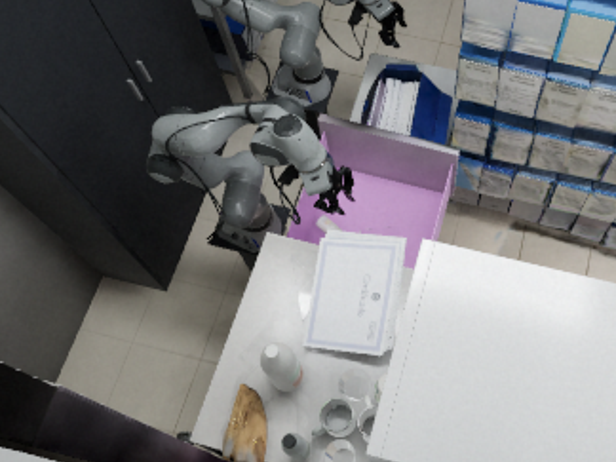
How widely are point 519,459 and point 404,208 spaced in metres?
1.31

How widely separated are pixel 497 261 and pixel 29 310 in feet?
7.33

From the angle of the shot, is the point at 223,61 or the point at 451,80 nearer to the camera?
the point at 451,80

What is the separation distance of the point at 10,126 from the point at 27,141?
9.5cm

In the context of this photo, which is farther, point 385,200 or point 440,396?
point 385,200

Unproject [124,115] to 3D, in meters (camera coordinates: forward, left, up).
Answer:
(2.719, 0.615, 0.400)

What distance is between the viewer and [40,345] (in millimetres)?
3235

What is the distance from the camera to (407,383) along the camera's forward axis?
1283 mm

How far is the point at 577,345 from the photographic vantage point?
49.90 inches

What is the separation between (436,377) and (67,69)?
1562mm

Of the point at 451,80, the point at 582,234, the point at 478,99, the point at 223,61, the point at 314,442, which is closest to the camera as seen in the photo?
the point at 314,442

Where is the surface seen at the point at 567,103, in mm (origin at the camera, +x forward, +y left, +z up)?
(2258, -802, 394)

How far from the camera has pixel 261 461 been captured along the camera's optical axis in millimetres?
1884

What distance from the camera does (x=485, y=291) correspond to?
1.32 meters

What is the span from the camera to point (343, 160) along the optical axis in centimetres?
247.3

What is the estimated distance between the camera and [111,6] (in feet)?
8.07

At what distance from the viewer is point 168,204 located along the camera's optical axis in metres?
3.26
